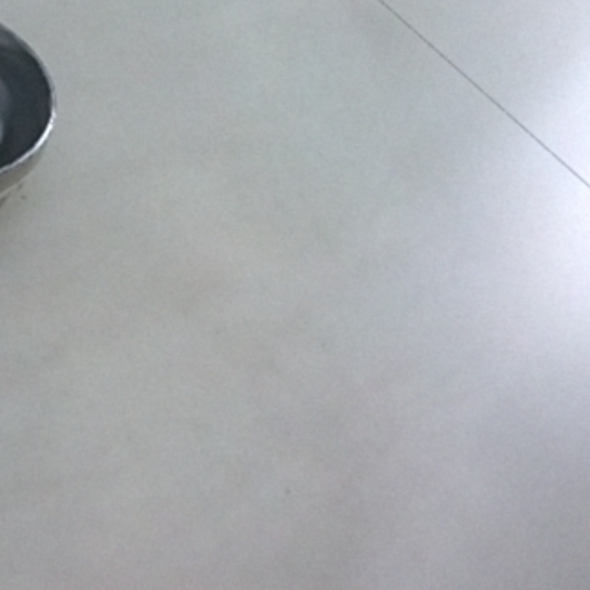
- the point at 317,578 camera distance: 30.8 cm
- the point at 394,523 camera distance: 34.4 cm
- the point at 388,297 camera distance: 44.3 cm
- the point at 459,57 camera distance: 68.5 cm
- the point at 286,135 camera distance: 50.2 cm
- the point at 410,15 camera distance: 69.8 cm
- lens-to-point at 132,401 distance: 32.0 cm
- the point at 388,297 → the point at 132,401 length: 18.9 cm
